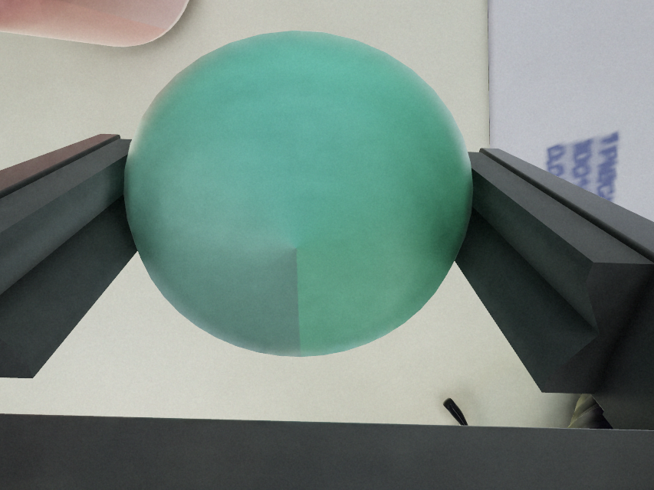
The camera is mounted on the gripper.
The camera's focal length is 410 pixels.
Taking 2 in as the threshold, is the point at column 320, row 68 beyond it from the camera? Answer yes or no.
Yes.

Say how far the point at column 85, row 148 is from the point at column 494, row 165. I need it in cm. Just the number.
8.5

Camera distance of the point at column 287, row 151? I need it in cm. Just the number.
6.6

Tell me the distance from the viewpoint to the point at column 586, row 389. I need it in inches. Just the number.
2.3

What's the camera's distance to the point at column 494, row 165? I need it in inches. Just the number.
3.5

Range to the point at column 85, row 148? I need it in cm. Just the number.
8.1

